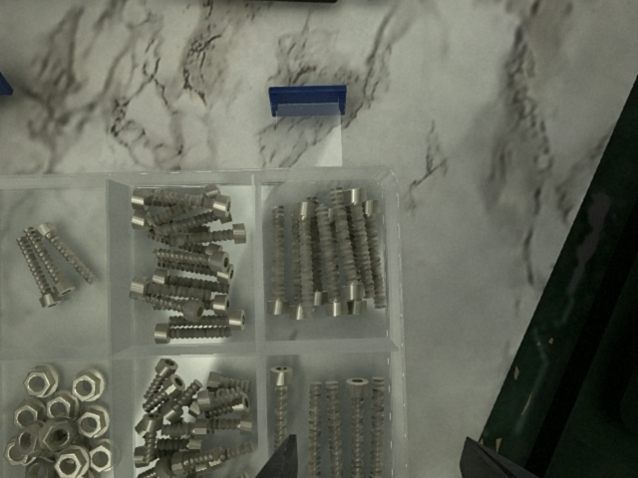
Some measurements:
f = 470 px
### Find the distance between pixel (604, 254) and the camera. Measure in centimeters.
20.0

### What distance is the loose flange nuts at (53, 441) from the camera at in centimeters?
16.5

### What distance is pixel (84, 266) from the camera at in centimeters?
17.4

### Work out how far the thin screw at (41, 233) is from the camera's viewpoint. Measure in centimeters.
17.1

